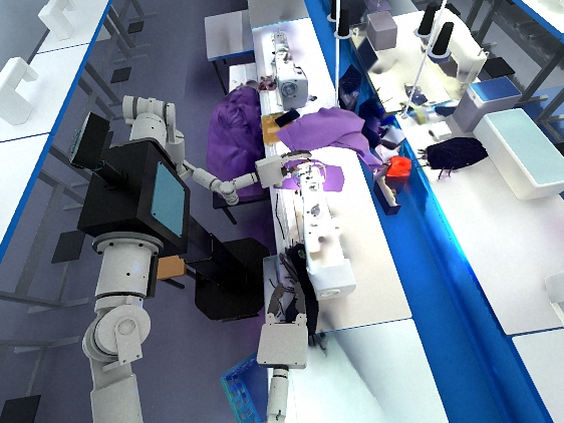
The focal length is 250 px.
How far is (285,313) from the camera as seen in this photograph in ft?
3.492

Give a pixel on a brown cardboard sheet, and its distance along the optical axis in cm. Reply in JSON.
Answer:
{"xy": [268, 118], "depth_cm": 167.5}

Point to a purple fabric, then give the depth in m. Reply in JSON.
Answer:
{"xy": [308, 136], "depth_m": 1.511}

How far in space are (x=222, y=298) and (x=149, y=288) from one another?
0.942 metres

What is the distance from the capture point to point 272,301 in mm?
926

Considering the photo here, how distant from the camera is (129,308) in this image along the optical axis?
2.013 feet

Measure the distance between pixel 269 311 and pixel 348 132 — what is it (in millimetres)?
1088

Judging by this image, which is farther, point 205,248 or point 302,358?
point 205,248

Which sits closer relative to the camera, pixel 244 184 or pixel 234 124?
pixel 244 184

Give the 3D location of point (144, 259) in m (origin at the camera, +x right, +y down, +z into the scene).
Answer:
(-0.386, 0.134, 0.727)

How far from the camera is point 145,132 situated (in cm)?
92.9

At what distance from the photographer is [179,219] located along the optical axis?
3.011 feet

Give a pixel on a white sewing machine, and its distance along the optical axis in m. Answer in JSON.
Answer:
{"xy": [325, 273], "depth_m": 0.913}

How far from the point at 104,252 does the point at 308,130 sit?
119.8cm

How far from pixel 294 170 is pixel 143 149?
706 millimetres

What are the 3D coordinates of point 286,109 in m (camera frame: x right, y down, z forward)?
(0.032, -0.666, 1.682)

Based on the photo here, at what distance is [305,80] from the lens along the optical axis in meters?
1.530

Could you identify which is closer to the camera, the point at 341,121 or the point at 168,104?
the point at 168,104

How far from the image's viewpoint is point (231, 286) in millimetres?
1638

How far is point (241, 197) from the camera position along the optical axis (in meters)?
1.784
